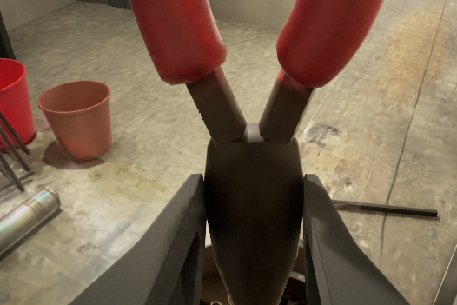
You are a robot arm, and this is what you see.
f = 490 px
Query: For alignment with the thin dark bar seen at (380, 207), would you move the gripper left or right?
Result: Confirmed: right.
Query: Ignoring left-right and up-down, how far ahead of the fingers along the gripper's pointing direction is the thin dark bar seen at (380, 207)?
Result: 22.6 cm.
